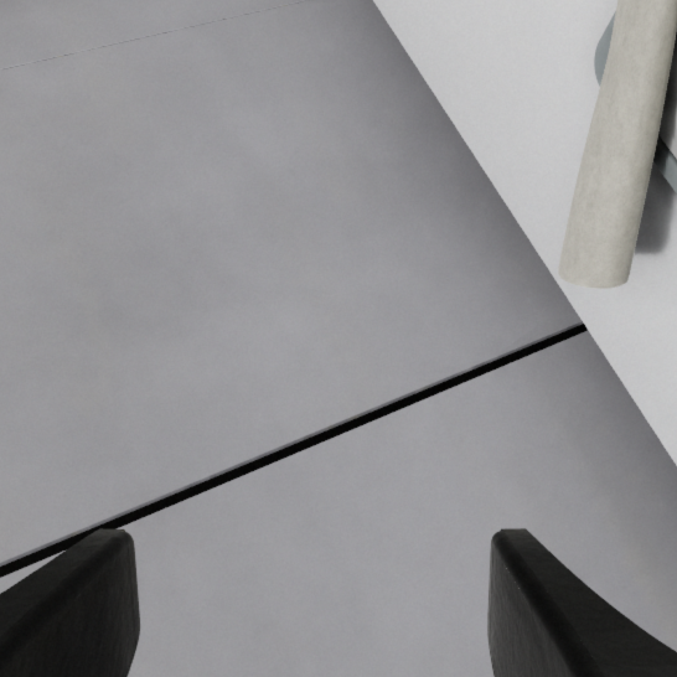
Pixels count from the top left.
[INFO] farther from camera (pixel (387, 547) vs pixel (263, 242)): pixel (263, 242)
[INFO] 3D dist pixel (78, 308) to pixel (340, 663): 22 cm
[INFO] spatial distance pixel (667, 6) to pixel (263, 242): 24 cm
